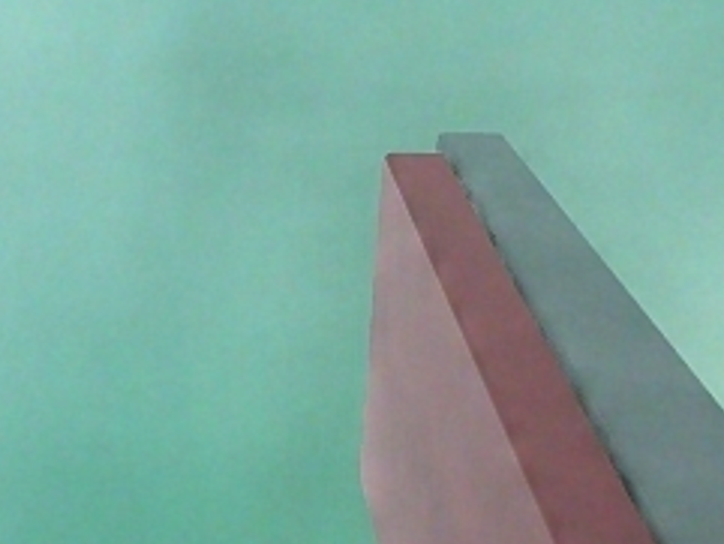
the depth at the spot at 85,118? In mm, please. approximately 133mm
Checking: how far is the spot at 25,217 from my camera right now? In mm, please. approximately 135mm
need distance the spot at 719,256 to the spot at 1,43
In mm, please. approximately 57mm
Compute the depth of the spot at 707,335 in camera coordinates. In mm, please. approximately 146mm
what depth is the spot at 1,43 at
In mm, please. approximately 130mm
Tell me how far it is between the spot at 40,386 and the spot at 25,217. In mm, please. approximately 14mm
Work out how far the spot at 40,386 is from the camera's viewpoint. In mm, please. approximately 140mm
